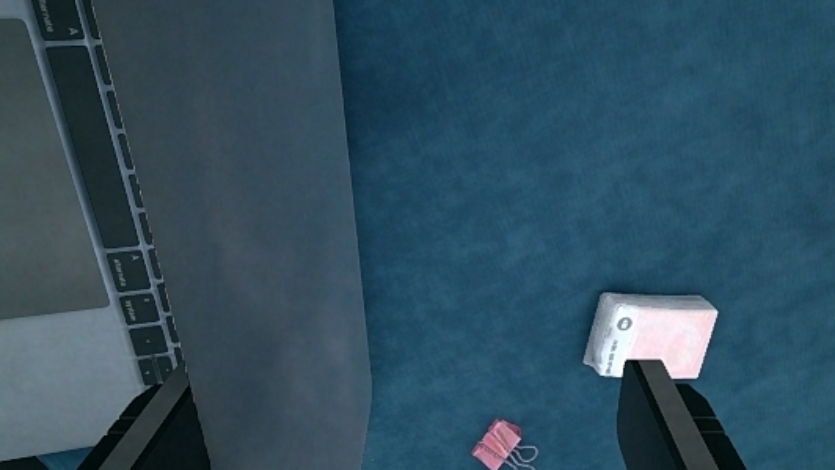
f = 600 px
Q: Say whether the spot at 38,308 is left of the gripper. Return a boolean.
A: true
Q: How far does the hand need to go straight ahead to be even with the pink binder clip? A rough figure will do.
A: The pink binder clip: 20 cm.
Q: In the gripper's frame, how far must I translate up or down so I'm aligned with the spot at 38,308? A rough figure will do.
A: The up/down offset of the spot at 38,308 from the tool axis, in the gripper's frame, is 6 cm down.
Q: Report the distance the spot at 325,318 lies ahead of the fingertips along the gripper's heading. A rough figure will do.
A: Roughly 8 cm ahead of the tips.
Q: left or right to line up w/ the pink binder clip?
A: Right!
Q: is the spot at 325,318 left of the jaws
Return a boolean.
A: true
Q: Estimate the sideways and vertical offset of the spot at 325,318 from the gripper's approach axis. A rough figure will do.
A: To center the spot at 325,318 on the tool axis, the gripper moves 4 cm to the left and 3 cm down.
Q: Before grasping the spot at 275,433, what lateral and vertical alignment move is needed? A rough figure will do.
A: Go 4 cm to the left and 3 cm down.
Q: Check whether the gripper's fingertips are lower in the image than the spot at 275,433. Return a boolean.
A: False.
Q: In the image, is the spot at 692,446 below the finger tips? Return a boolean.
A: True.
